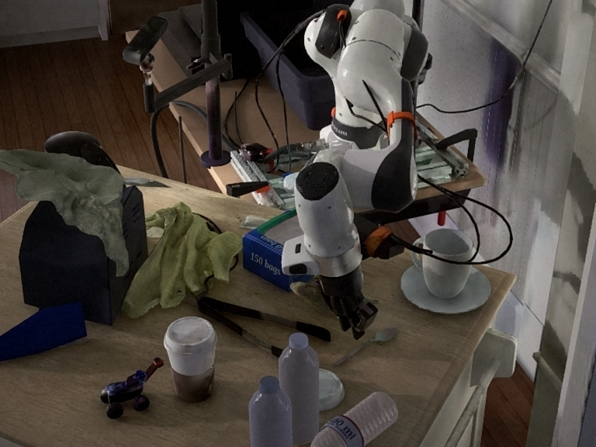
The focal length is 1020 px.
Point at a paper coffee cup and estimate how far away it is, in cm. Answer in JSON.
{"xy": [186, 382], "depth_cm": 169.1}
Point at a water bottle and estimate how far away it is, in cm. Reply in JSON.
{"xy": [268, 414], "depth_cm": 146.4}
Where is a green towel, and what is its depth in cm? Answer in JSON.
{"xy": [184, 247], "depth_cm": 199.9}
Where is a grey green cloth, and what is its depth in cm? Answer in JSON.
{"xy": [38, 177], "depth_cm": 182.3}
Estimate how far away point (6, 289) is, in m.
1.996
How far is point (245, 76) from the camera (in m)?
2.939
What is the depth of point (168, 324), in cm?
189.8
